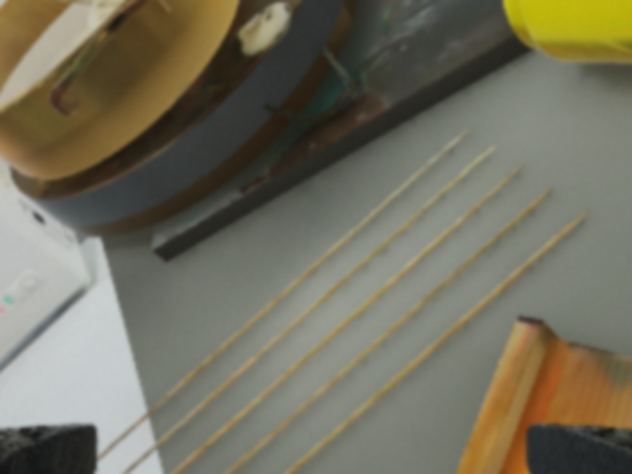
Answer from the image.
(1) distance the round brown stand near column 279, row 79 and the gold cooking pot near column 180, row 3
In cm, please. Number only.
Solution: 10.1
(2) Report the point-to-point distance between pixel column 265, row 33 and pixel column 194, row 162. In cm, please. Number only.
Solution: 11.7
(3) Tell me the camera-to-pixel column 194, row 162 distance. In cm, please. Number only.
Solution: 59.9
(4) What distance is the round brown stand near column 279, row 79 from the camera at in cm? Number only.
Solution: 59.8
